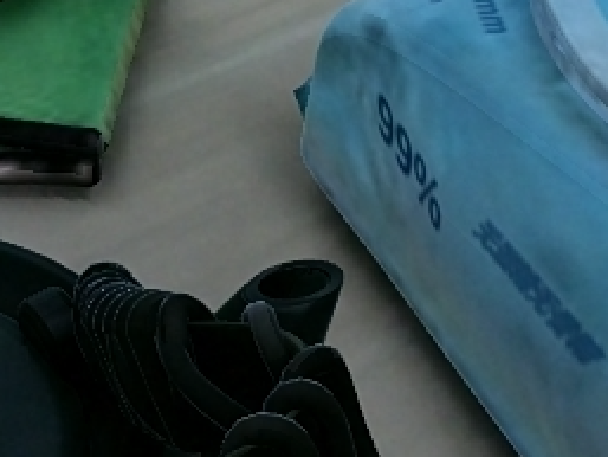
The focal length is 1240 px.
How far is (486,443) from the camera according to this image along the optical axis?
8.25 inches

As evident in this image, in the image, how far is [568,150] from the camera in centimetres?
18.0

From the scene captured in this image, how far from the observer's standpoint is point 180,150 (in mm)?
277

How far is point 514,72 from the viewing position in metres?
0.19

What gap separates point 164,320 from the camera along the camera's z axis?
0.11 m

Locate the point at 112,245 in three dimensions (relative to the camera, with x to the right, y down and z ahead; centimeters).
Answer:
(-3.8, 0.3, 25.5)

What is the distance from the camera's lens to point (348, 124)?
0.23 meters

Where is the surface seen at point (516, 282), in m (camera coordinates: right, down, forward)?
(0.032, 0.008, 0.188)

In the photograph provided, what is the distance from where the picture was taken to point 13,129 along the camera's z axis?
265mm

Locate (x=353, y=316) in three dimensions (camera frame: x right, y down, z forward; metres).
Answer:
(0.009, 0.016, 0.234)

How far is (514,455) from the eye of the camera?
0.21 m

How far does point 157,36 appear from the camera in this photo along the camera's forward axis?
31.2cm
